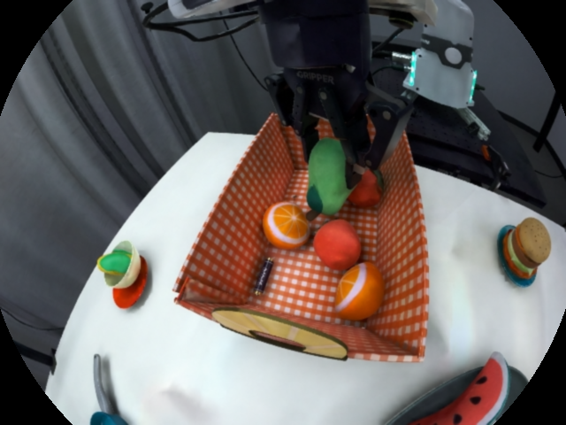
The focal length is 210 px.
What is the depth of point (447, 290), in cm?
17.3
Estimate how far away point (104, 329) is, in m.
0.212
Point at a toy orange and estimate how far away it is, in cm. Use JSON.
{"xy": [364, 296], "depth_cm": 14.7}
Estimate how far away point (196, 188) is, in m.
0.359
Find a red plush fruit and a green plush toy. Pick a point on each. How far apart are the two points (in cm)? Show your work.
Red plush fruit: at (329, 239), depth ≈ 19.1 cm
Green plush toy: at (323, 201), depth ≈ 20.2 cm
Offset across the image ≈ 3.7 cm
Depth offset = 20.2 - 19.1 = 1.1 cm
Distance = √(offset across the image² + depth offset²) = √(3.7² + 1.1²) = 3.9 cm
